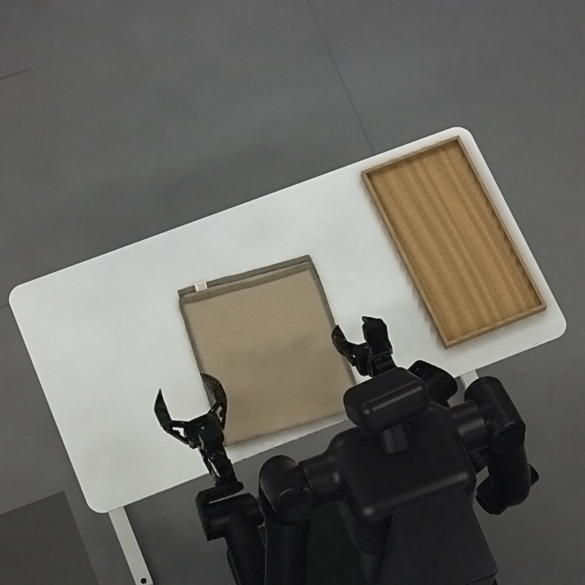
**How far does the camera sit from the spot at pixel 351,312? Answer in feet. Round it. Tell me briefly.**
15 feet, roughly.

**Can you measure the spot at pixel 372,169 to the spot at pixel 383,284? Answer in feet. Round it. Tell me briefly.**
Estimated: 1 foot.

**In this image, is the wooden tray wall at 391,164 over 8 feet away from the camera?**
Yes.

**what depth is the spot at pixel 541,254 at
Answer in feet. Round it. Tell me briefly.**
Around 18 feet.

**Which object has the greater depth, the spot at pixel 383,284 or the spot at pixel 582,0? Tell me briefly.**
Looks like the spot at pixel 582,0.

